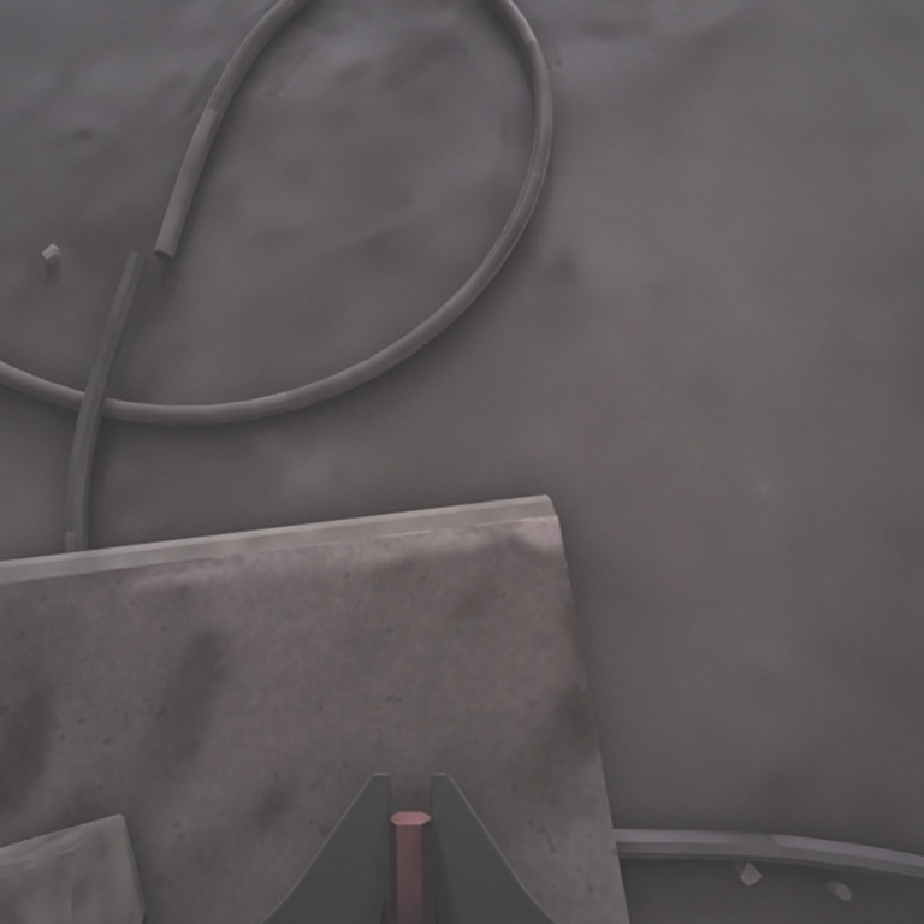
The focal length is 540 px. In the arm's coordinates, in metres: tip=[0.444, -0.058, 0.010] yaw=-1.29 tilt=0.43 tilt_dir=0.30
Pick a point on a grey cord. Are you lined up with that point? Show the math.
Grey cord: pixel (702, 847)
Where the gripper would land: (411, 787)
Gap right in the picture ≈ 0.056 m
Gap up in the picture ≈ -0.014 m
Picture right, in the arm's axes = (cos(yaw), sin(yaw)) = (cos(-1.29), sin(-1.29)) = (0.277, -0.961)
Picture up, in the arm's axes = (-sin(yaw), cos(yaw)) = (0.961, 0.277)
Move = gap right * picture right + gap up * picture up = 0.056 * (0.277, -0.961) + (-0.014) * (0.961, 0.277) = (0.002, -0.058) m
Target = tip + move = (0.444, -0.058) + (0.002, -0.058) = (0.446, -0.116) m
Distance to move = sqrt(0.002^2 + (-0.058)^2) = 0.058 m
Lined up (within 0.02 m)? 0.058 >= 0.02, so no
